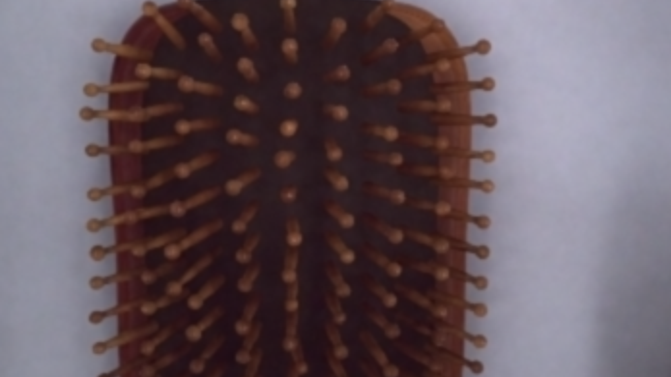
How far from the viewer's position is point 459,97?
0.153 m

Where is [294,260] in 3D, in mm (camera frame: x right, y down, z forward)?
(-8, 15, 137)

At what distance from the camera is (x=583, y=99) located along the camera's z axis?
0.560 ft

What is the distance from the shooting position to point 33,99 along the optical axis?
0.164 metres

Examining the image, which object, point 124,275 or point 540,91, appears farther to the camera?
point 540,91

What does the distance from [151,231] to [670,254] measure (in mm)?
133

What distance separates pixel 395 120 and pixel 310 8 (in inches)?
1.20

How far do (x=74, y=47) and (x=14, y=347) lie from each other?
8.0cm

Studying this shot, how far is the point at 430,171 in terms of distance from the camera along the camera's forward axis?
0.138m

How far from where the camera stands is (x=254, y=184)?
0.143 meters

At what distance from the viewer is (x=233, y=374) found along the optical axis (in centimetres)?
15.2

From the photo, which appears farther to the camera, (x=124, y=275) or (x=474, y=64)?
(x=474, y=64)

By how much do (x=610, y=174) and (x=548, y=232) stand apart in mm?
21

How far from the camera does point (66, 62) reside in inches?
6.42

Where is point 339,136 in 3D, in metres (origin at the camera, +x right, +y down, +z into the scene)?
(0.001, -0.011, 0.143)

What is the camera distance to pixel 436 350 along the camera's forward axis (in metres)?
0.158

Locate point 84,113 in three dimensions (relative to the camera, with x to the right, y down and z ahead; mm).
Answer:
(-51, -15, 136)

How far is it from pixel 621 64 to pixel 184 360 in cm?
12.7

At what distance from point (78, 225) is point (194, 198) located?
0.175 feet

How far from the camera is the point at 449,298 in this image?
153 mm
